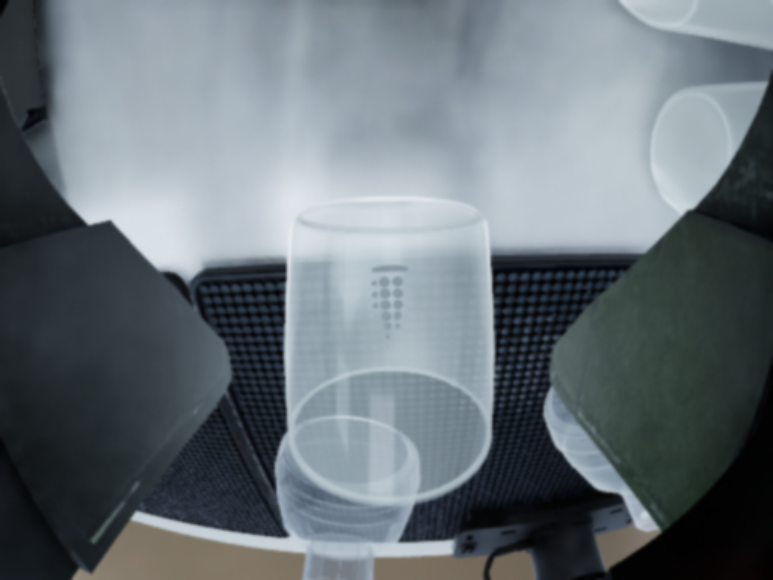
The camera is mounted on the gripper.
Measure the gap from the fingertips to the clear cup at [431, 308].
Approximately 1.8 cm
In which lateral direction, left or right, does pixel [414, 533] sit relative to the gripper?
Right
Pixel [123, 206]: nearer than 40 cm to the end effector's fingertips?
Yes
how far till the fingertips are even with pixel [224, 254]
Approximately 9.2 cm
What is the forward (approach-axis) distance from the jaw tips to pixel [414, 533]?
Approximately 15.7 cm
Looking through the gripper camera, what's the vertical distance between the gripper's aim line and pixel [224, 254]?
Up: 0.6 cm
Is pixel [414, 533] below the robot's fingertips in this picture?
Yes
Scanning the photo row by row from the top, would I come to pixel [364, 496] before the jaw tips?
No
